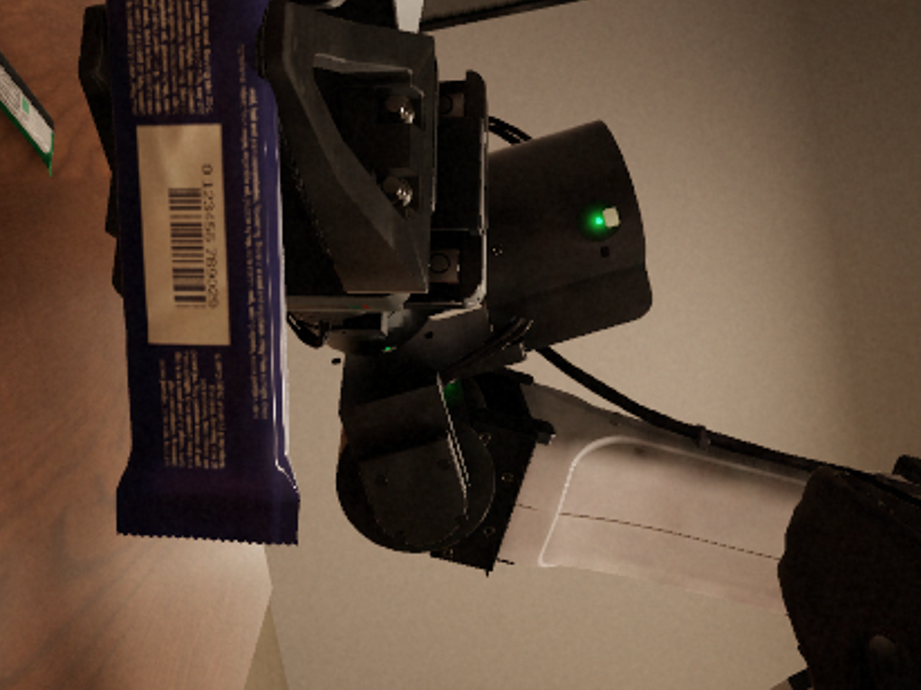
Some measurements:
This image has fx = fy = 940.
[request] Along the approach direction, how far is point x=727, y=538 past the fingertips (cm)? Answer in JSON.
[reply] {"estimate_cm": 17.9}
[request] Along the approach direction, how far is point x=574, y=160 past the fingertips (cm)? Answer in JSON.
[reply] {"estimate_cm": 22.2}
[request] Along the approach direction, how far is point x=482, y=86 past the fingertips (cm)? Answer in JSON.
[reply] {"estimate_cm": 17.7}
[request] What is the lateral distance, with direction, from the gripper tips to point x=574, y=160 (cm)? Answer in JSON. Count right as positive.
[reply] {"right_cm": 8.6}
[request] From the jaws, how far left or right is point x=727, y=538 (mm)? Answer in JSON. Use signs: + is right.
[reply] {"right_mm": 147}
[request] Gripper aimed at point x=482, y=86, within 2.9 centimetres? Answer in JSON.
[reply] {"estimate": false}
